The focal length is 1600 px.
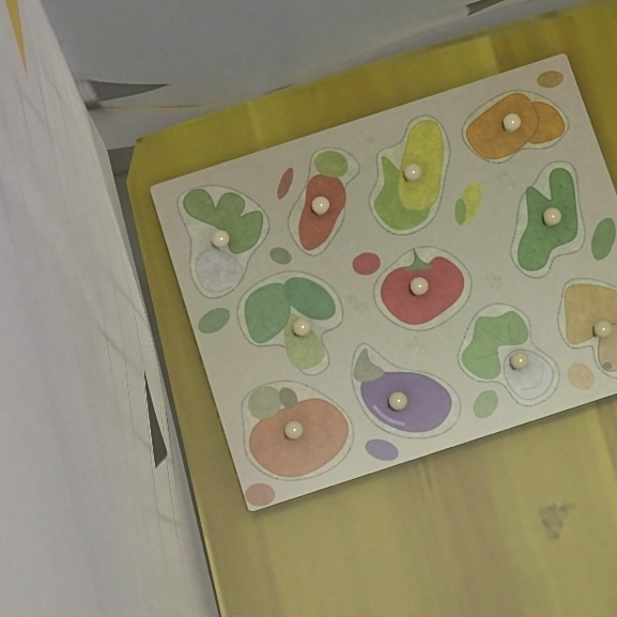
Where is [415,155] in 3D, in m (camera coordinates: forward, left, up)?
(1.070, -0.071, 0.102)

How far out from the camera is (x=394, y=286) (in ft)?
3.444

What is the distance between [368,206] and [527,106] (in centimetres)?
12.9

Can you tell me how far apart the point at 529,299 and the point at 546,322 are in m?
0.018

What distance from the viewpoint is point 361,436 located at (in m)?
1.027

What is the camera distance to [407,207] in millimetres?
1062

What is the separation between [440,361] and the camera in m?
1.038

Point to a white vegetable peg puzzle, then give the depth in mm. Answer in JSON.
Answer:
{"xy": [472, 193], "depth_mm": 1064}

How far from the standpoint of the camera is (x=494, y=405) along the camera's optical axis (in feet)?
3.383

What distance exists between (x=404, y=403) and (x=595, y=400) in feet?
0.406

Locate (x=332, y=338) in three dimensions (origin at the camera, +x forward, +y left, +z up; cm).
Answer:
(104.2, -1.5, -1.9)

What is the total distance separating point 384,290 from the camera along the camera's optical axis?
1.049 metres

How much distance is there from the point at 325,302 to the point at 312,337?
2.5 centimetres

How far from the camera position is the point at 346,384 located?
1.035m

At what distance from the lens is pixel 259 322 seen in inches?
41.14
